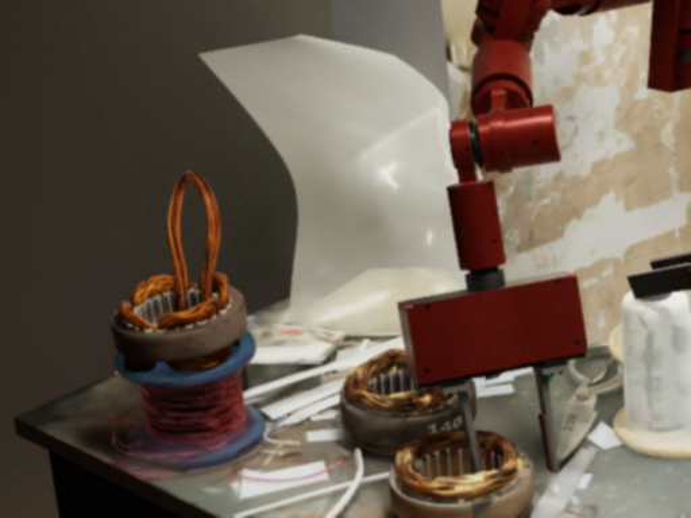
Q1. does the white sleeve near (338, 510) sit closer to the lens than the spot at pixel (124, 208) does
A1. Yes

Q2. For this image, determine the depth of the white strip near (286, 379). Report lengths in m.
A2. 2.79 m

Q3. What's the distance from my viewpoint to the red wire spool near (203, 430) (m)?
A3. 2.70 m

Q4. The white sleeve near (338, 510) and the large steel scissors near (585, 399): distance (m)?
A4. 0.31 m

